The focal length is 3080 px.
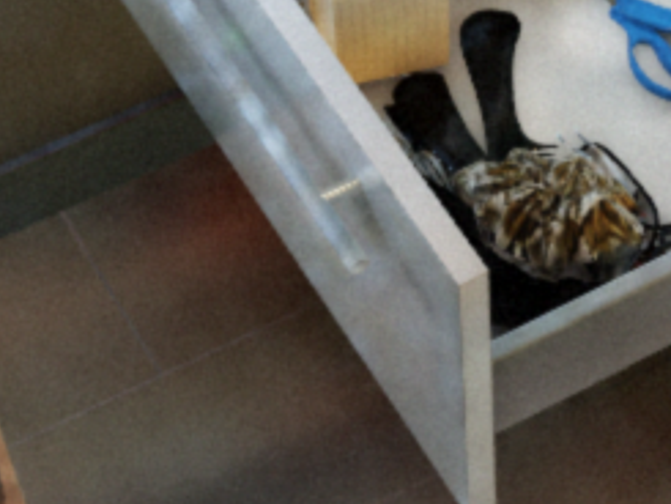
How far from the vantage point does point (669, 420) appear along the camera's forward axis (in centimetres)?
249.6

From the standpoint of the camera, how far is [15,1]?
243.6cm

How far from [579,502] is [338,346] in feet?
0.813

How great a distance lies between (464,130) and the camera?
6.160ft

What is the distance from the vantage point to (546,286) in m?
1.786

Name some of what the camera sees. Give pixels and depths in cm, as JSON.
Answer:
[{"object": "scrunchie", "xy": [592, 228], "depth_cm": 176.5}]

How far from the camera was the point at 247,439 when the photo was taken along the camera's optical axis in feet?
8.216

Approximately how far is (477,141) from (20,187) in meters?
0.791

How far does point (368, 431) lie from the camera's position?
250.4 centimetres

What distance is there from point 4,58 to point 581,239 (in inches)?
33.07

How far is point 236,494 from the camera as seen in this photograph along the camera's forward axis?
2475mm

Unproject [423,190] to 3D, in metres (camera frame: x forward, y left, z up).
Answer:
(1.631, -0.046, 0.033)

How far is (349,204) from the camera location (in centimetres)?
172.7

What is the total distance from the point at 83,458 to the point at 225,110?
66.6 cm

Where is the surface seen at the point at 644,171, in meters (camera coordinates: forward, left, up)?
(1.866, -0.188, 0.049)
